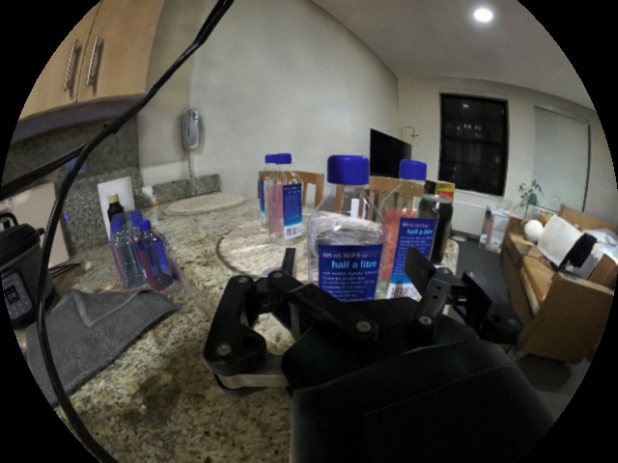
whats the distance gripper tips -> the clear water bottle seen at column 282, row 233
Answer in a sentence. The Euclidean distance from the gripper fingertips to the clear water bottle seen at column 282, row 233 is 25.0cm.
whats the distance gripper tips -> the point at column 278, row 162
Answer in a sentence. The Euclidean distance from the gripper fingertips to the point at column 278, row 162 is 27.0cm.
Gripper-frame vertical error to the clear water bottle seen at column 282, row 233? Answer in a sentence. The up/down move of the end effector in its own frame that lines it up with the clear water bottle seen at column 282, row 233 is 6.7cm down.
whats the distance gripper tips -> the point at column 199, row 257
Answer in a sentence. The Euclidean distance from the gripper fingertips to the point at column 199, row 257 is 33.0cm.
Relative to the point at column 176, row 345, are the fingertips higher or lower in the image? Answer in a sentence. In the image, the fingertips appear higher than the point at column 176, row 345.
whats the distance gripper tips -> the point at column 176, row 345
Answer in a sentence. The Euclidean distance from the gripper fingertips to the point at column 176, row 345 is 35.6cm.
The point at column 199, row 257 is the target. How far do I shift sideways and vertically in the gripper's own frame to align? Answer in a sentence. To line the gripper up with the point at column 199, row 257 in its own frame, it should move 25.3cm left and 10.3cm down.
